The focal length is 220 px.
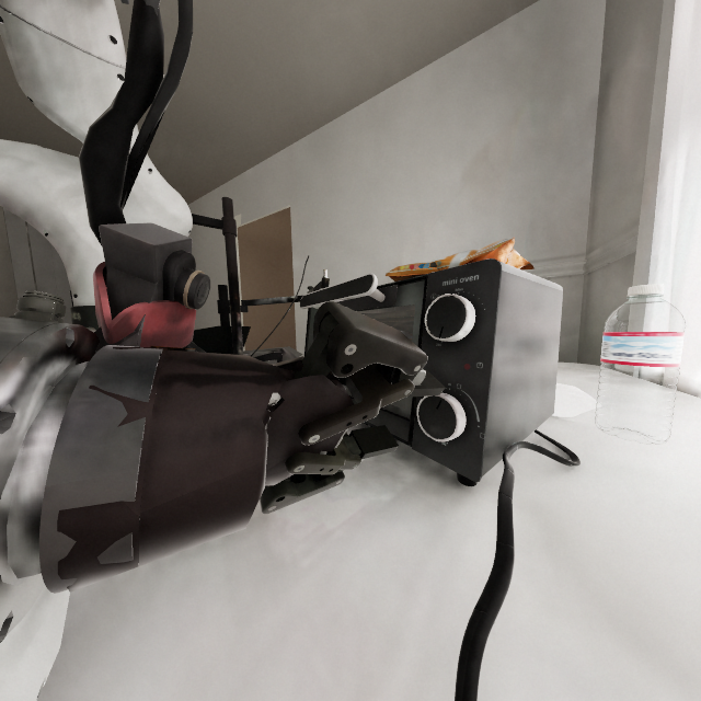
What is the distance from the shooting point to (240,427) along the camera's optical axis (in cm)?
7.5

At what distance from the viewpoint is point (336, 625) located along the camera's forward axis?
0.365 ft

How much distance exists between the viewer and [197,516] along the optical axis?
67mm

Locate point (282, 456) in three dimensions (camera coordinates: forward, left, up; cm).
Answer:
(11.3, 3.5, -5.4)

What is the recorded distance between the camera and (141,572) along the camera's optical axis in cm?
13.8

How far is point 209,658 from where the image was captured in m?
0.10

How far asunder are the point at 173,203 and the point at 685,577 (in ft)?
2.41

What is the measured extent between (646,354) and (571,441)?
133 mm

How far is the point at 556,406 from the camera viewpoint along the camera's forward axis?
39.9cm

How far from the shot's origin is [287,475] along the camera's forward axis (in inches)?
5.09

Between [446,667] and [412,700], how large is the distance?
0.02 meters

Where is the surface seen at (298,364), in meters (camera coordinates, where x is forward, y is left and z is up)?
(0.101, 0.024, -0.006)

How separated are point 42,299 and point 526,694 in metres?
0.23

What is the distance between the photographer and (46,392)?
5.9cm

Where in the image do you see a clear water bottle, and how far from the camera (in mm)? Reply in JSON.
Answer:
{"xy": [639, 370], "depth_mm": 266}

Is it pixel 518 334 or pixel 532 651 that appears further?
pixel 518 334

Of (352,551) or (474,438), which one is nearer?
(352,551)

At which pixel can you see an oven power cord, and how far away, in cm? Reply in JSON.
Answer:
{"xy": [479, 641], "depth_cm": 7.0}

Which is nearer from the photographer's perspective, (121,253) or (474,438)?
(121,253)
